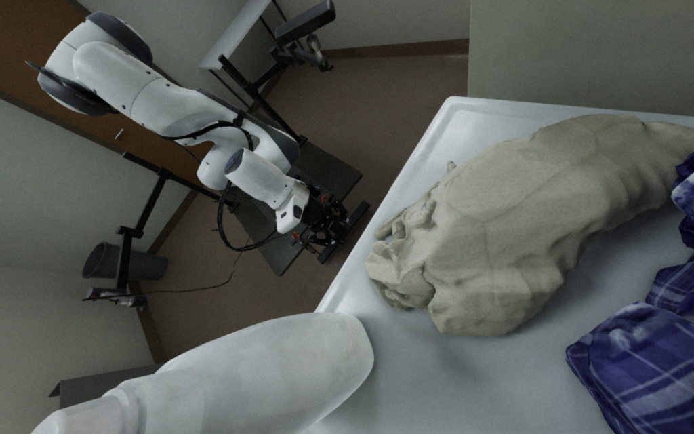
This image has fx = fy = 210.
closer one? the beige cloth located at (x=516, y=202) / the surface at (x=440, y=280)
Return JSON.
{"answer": "beige cloth located at (x=516, y=202)"}
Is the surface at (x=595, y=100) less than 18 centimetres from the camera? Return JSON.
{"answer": false}
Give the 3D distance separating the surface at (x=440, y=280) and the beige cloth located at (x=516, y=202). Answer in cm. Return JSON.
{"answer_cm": 11.5}
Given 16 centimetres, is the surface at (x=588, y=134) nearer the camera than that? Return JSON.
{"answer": false}
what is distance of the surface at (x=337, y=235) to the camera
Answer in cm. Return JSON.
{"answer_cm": 168.7}
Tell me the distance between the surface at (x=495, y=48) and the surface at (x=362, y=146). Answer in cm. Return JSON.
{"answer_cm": 166.5}
